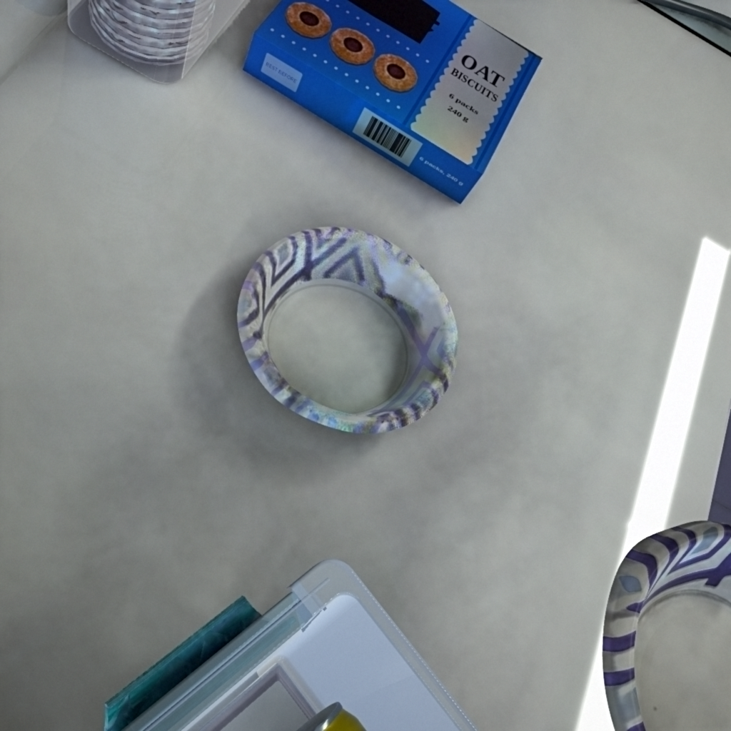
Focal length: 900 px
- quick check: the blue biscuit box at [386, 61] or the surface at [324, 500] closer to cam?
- the surface at [324, 500]
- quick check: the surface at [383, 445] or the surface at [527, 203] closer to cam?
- the surface at [383, 445]
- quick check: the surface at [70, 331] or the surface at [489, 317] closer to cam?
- the surface at [70, 331]
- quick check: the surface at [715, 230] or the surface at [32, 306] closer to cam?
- the surface at [32, 306]
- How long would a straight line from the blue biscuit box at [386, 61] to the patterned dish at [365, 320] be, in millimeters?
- 209 millimeters
